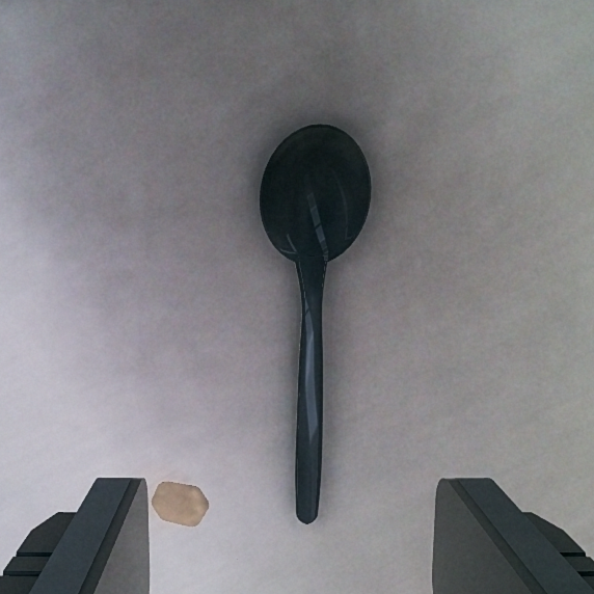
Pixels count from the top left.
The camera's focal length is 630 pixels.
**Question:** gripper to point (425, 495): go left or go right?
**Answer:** right

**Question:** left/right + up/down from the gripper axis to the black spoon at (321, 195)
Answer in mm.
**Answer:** 14mm to the right / 52mm up

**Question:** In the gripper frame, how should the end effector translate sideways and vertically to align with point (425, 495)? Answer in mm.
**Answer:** 49mm to the right / 41mm down

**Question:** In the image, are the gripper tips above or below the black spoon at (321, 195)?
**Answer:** below

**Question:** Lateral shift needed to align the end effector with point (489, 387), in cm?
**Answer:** 6.6cm to the right

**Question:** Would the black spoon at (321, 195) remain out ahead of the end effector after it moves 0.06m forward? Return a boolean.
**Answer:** true

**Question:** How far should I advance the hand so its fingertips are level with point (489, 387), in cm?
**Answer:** approx. 9.9cm

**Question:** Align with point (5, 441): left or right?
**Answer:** left

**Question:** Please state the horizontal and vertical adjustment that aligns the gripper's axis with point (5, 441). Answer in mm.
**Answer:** 80mm to the left / 22mm down

